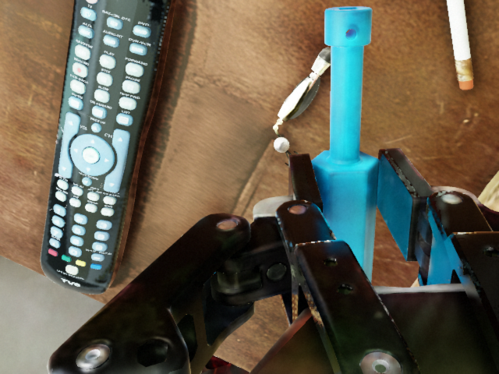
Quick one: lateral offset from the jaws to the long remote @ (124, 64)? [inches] 3.8 inches left, roughly.
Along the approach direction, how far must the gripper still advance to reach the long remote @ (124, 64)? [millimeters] 103 millimeters.
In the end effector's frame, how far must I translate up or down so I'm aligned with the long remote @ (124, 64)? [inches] It's 0.7 inches up in the gripper's frame.
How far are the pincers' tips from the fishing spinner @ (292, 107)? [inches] Close to 4.3 inches.
